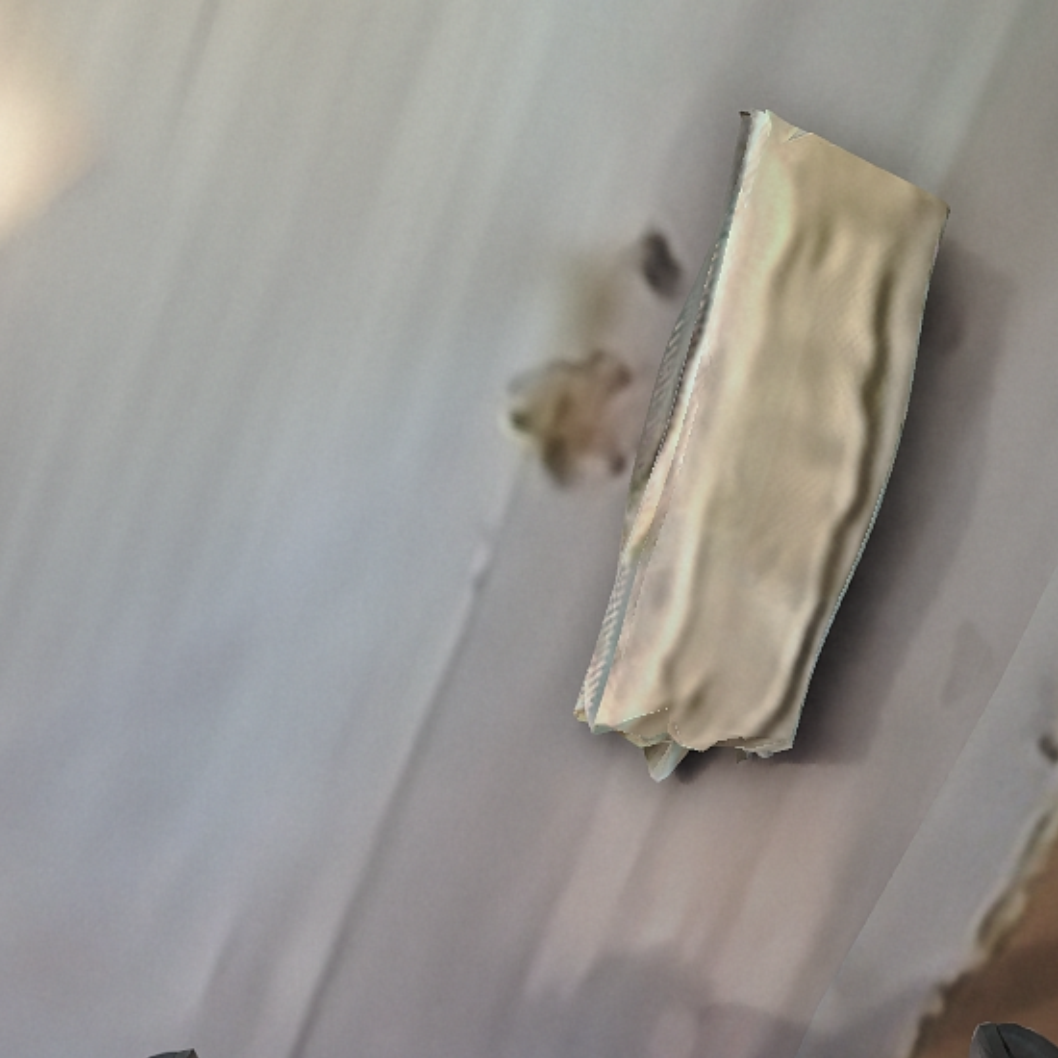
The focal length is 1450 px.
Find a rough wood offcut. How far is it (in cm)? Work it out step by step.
Pixel: (764, 589)
Edges: (663, 778), (857, 155)
Apparent size = √((857 − 663)² + (778 − 155)²) = 653 px
Physical size ≈ 6.1 cm
Distance = focal length × physical size ÷ apparent size = 1450 × 6.1 ÷ 653 = 13.5 cm
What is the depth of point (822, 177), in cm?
12.4
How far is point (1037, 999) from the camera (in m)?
0.156
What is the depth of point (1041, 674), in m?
0.147
